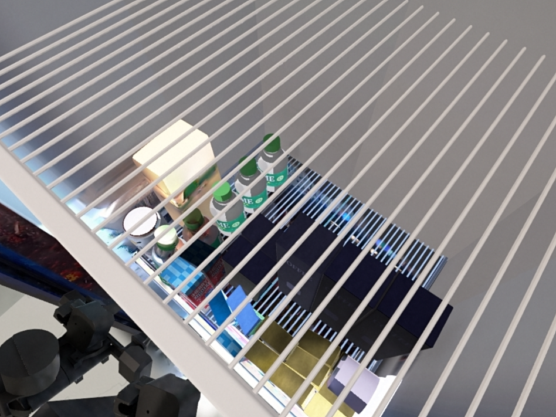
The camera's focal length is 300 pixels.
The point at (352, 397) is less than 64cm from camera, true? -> Yes.
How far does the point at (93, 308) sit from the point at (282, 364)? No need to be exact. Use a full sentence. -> Measured in 3D, the distance from the point at (282, 364) to the point at (93, 308) is 28cm.
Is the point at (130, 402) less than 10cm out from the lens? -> No.
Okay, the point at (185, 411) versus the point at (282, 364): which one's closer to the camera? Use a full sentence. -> For the point at (185, 411) versus the point at (282, 364), closer to the camera is the point at (185, 411).
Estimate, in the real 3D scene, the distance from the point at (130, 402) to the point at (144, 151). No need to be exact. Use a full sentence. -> The 3D distance between the point at (130, 402) and the point at (144, 151) comes to 31cm.
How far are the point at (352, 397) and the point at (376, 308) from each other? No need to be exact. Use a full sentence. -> distance from the point at (352, 397) to the point at (376, 308) is roughly 11cm
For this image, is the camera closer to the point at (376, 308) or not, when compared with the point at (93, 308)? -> Yes.
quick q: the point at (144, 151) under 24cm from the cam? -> No.
